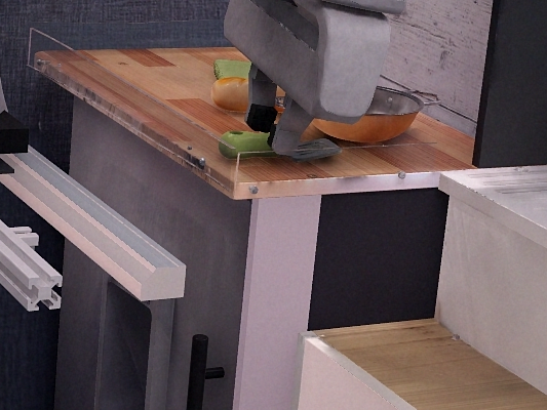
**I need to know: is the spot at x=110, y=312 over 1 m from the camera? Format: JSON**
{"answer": true}

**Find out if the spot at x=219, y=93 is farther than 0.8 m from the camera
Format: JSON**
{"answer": true}

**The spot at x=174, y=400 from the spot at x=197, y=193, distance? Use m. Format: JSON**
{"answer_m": 0.17}

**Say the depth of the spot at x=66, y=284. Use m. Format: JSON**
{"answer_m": 1.56}

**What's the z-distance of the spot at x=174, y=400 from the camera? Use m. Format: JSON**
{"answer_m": 1.37}

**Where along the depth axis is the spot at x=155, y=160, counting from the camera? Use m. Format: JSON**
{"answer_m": 1.37}

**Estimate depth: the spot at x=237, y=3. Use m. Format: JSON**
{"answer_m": 1.31}

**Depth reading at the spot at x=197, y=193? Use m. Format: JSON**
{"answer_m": 1.31}

